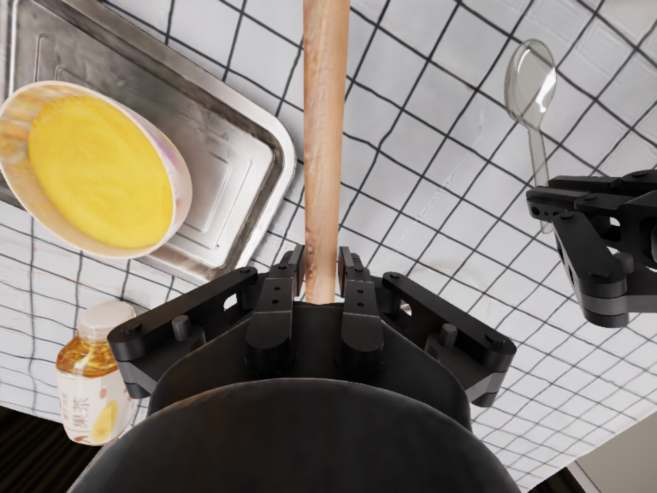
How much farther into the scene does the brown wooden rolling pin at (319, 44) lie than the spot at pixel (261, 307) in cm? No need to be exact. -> Depth difference is 3 centimeters.
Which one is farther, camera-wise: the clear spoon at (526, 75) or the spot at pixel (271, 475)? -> The clear spoon at (526, 75), I'd say.
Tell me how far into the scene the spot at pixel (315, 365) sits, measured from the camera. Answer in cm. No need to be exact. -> Its depth is about 6 centimeters.
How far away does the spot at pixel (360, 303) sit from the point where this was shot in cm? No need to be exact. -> About 8 centimeters.
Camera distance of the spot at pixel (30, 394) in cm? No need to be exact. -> Its depth is about 31 centimeters.
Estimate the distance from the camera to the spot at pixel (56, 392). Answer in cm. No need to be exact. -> 30 centimeters from the camera.
